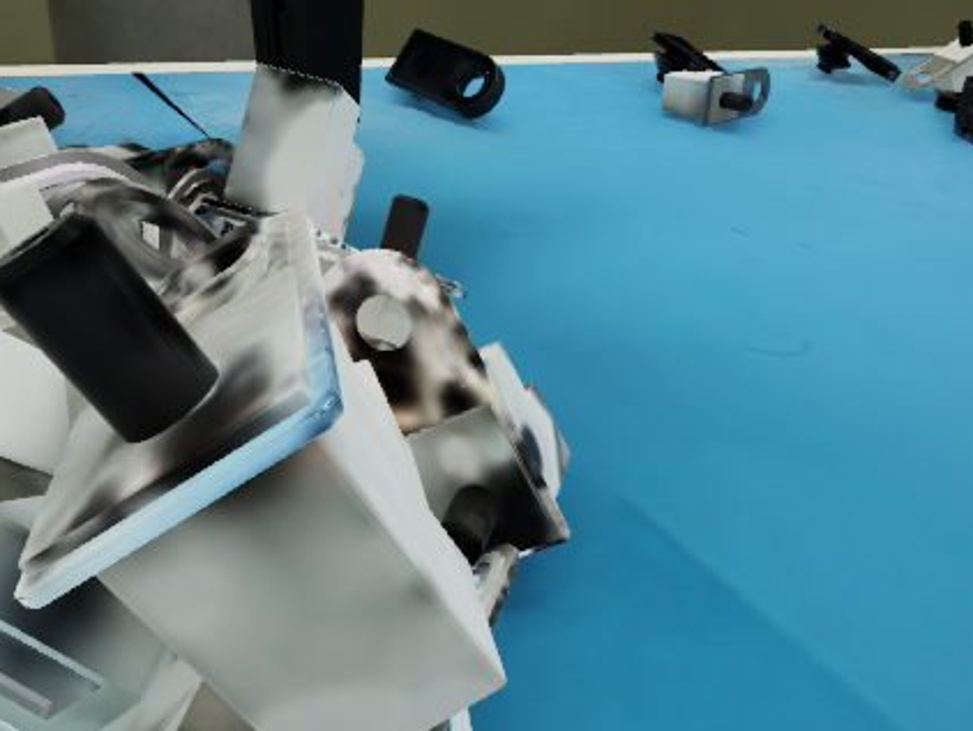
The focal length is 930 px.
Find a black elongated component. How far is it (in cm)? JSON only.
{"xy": [436, 79], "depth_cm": 30.9}
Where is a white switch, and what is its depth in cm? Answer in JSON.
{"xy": [305, 476], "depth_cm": 4.4}
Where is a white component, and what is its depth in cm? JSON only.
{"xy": [695, 95], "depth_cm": 32.9}
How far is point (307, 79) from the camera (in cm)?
13.1
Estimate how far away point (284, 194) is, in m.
0.132
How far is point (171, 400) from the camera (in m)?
0.044
